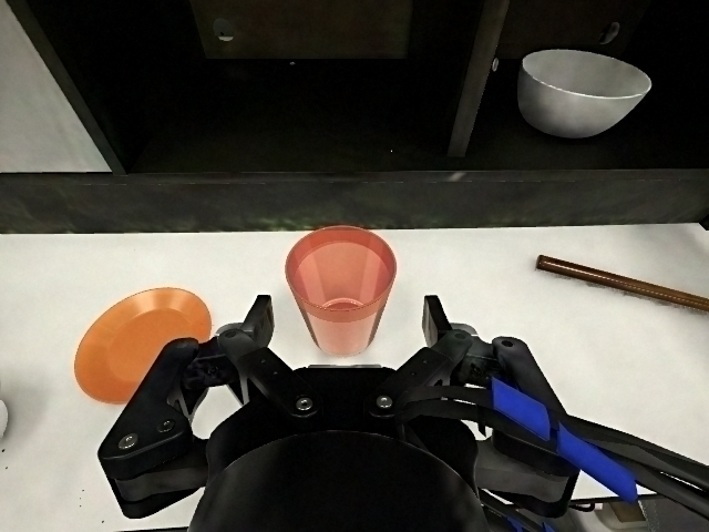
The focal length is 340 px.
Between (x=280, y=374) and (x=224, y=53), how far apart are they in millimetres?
508

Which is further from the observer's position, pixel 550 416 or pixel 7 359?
pixel 7 359

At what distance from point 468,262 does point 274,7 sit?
1.316 feet

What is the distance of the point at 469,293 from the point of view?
12.56 inches

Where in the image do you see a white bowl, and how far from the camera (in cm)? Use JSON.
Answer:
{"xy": [562, 96], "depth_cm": 30.4}

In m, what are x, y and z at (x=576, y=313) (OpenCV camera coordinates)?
(0.199, 0.042, 0.306)

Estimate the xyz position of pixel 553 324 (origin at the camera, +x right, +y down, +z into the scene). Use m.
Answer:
(0.174, 0.051, 0.298)

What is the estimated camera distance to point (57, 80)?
238 millimetres

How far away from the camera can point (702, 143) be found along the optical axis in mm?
341

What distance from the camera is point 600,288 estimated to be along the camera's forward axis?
1.062 ft

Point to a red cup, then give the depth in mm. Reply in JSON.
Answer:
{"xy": [341, 294], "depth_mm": 305}

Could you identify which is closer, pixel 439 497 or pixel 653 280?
pixel 439 497

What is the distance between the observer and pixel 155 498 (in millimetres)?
104

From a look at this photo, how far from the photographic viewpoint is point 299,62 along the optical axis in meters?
0.47

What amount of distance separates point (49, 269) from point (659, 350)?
1.830 feet

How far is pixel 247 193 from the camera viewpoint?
0.33m

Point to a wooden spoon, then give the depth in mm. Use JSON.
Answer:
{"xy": [569, 268], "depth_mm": 324}

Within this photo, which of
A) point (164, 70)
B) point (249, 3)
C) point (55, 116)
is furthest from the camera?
point (249, 3)

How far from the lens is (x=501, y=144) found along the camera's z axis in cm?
33.7

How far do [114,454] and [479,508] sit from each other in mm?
97
